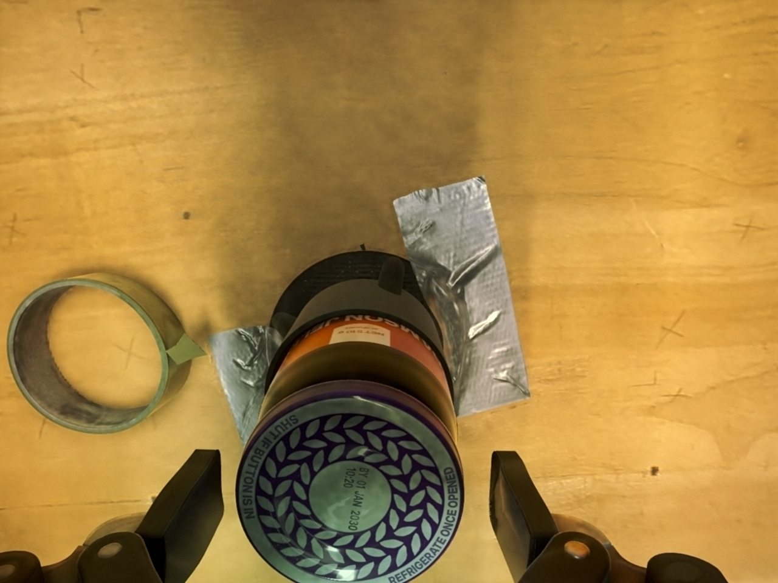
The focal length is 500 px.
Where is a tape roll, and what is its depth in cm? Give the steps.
Pixel: (173, 341)
Opposite edges: (43, 284), (147, 416)
Size in the image = √((147 − 43)² + (416 − 284)²) = 168 px
Physical size ≈ 8.1 cm
Depth = focal length × physical size / size in the image = 500 × 8.1 / 168 = 24.1 cm
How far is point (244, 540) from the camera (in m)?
0.300
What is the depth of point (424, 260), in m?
0.264
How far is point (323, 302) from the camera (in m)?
0.226
